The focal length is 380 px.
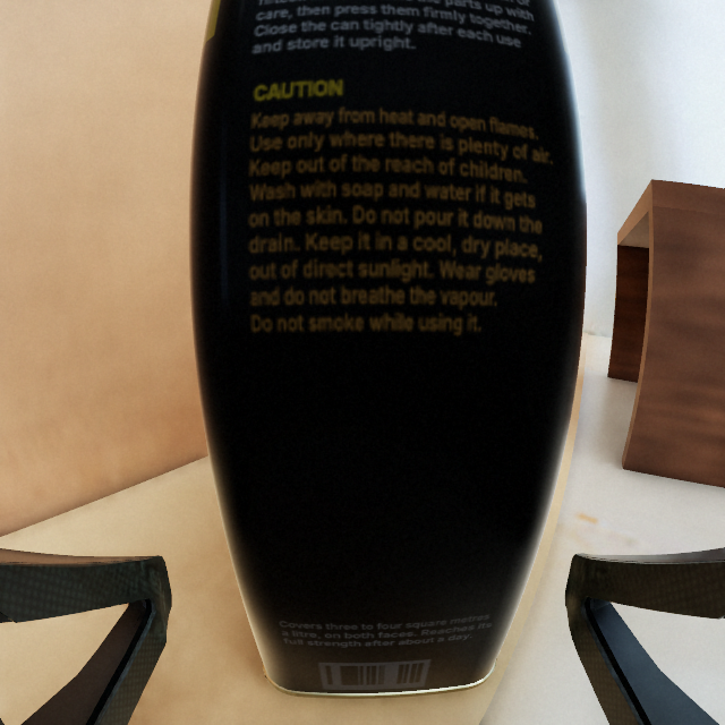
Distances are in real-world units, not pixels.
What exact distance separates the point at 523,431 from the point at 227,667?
13.4 cm

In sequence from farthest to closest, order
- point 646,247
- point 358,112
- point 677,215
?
point 646,247
point 677,215
point 358,112

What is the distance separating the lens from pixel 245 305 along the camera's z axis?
6.3 cm

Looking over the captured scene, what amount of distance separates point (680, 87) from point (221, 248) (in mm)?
1234

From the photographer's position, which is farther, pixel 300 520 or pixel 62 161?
pixel 62 161

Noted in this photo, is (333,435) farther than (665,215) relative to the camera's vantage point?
No

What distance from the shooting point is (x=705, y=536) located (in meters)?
0.147

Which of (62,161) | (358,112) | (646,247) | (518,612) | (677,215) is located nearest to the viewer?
(358,112)

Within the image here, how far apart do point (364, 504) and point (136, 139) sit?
259mm

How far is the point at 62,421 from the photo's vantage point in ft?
0.593

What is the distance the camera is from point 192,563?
0.157 m

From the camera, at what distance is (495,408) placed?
0.068m

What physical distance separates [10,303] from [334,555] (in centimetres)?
21.8

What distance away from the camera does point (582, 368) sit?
0.525m

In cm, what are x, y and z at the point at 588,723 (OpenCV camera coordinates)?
(8.0, 12.7, 7.1)

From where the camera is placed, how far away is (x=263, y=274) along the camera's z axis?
6.2 cm

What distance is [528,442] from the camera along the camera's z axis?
0.070m

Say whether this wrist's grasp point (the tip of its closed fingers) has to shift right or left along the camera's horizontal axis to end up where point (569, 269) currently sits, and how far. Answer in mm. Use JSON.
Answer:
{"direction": "right", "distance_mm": 38}

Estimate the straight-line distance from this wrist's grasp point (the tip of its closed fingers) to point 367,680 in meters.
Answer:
0.054

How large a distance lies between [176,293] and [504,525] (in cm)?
24.6

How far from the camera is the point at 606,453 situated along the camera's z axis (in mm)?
270

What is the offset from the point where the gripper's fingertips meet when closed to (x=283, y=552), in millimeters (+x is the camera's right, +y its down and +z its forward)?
(-19, -9, 6)

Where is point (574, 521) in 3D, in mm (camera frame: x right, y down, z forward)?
(130, 97, 191)

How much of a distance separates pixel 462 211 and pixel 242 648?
160 mm

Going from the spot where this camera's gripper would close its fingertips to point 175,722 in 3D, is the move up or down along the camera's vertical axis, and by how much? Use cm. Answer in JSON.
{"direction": "down", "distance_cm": 6.9}

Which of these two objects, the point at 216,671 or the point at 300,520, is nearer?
the point at 300,520

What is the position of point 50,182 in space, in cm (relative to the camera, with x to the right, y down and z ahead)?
(-18.3, -10.6, 15.0)
